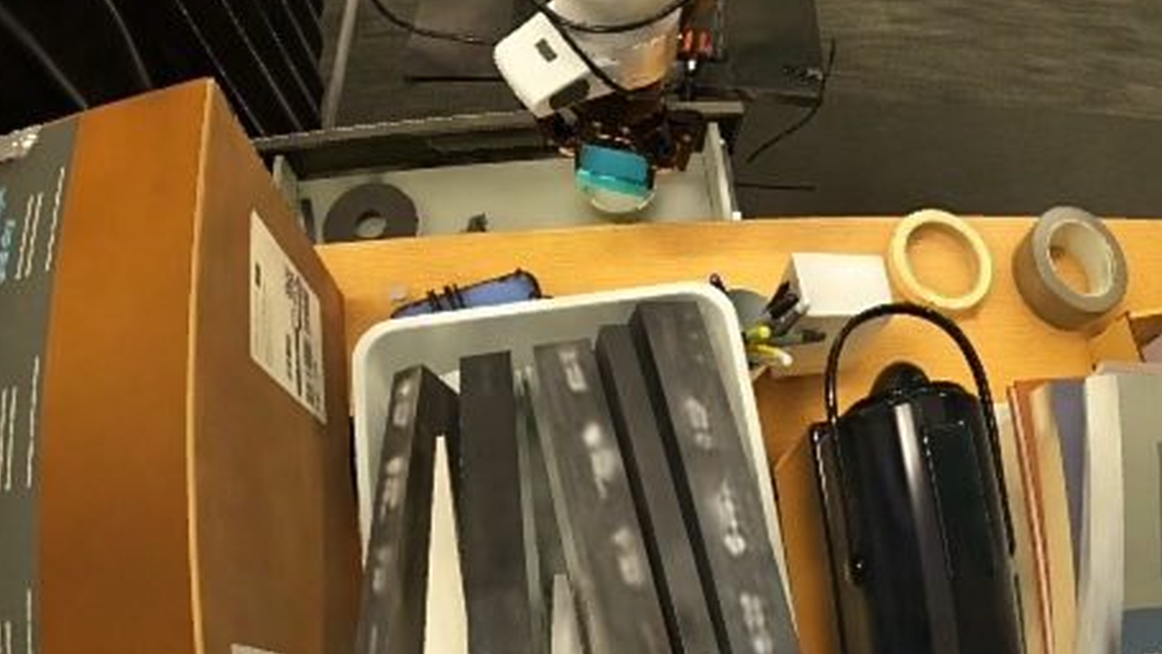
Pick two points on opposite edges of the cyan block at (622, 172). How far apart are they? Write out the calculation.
Actual size ≈ 6.1 cm
Edges: (582, 163), (648, 178)
Apparent size = √((648 − 582)² + (178 − 163)²) = 68 px
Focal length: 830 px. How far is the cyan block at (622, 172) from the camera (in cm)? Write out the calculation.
Distance = focal length × actual size / apparent size = 830 × 6.1 / 68 = 74.5 cm
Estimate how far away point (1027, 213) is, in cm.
180.6
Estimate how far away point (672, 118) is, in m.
0.637
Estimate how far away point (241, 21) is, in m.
1.502
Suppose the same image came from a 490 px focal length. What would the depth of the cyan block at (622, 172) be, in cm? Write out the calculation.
Distance = focal length × actual size / apparent size = 490 × 6.1 / 68 = 44.0 cm
